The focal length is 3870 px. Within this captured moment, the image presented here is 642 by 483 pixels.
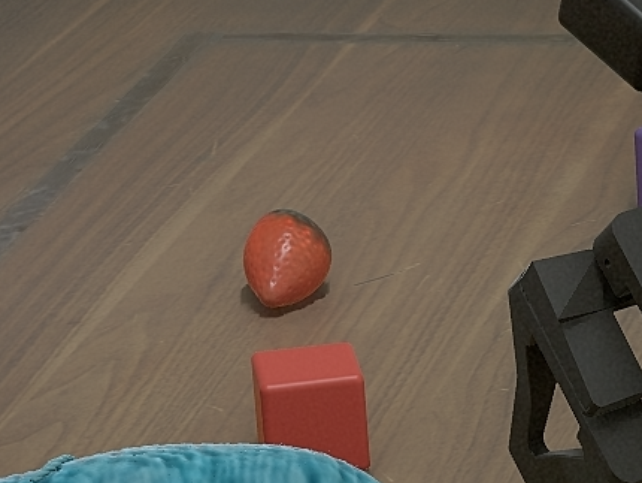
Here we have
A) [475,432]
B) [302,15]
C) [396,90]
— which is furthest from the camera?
[302,15]

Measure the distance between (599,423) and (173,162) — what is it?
35.21 inches

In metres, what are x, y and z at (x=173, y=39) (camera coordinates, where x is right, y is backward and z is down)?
(-0.082, -2.159, -0.113)

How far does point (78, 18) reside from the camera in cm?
221.5

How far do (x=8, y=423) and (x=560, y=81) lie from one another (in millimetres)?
505

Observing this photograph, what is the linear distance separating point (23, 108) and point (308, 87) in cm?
15.2

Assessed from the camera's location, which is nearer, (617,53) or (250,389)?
(617,53)

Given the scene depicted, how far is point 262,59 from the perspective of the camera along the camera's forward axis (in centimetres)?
211.0

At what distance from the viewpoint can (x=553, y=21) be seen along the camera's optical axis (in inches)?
84.10

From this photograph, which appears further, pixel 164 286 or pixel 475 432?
pixel 164 286

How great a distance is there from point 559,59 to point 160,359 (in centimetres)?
45.7

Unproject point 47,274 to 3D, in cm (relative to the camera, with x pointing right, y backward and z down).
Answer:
(-12.8, -180.0, 1.5)

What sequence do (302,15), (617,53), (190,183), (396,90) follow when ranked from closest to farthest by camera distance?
(617,53), (190,183), (396,90), (302,15)

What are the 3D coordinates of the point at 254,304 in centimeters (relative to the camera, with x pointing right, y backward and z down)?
(-3.0, -174.1, 2.8)

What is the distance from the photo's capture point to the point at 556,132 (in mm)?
1947

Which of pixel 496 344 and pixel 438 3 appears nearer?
pixel 496 344

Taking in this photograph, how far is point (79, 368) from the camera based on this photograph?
5.513 ft

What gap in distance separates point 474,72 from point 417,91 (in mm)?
42

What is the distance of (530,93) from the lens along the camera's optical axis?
6.604 ft

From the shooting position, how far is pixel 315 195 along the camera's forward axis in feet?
6.17

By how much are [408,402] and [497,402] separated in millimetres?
38

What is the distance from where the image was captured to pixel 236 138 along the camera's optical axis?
1.98 meters

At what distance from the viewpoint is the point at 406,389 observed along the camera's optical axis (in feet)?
5.34
